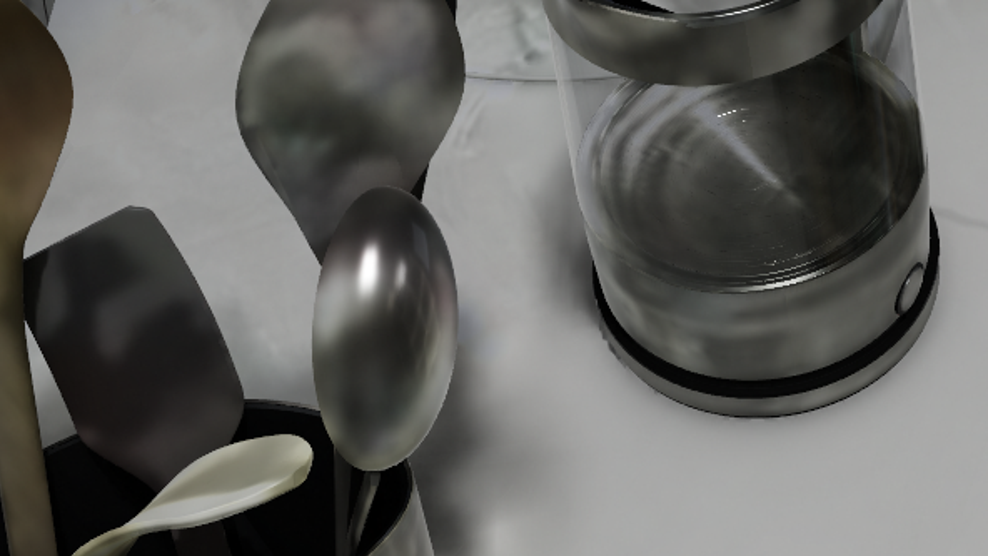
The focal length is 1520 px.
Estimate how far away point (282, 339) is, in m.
0.75
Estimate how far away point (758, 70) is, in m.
0.52
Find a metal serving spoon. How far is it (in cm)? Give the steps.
Location: (398, 323)
Edge pixels: (314, 376), (450, 376)
Apparent size = 450 - 314 = 136 px
Actual size: about 4.2 cm
Distance = focal length * actual size / apparent size = 1520 * 4.2 / 136 = 46.9 cm
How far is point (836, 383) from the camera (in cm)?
65.1
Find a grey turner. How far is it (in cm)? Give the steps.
Location: (127, 343)
Edge pixels: (60, 391), (213, 314)
Apparent size = sqrt((213 - 60)^2 + (391 - 314)^2) = 171 px
Actual size: about 6.1 cm
Distance = focal length * actual size / apparent size = 1520 * 6.1 / 171 = 54.2 cm
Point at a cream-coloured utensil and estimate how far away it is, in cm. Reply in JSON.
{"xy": [244, 480], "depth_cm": 48.1}
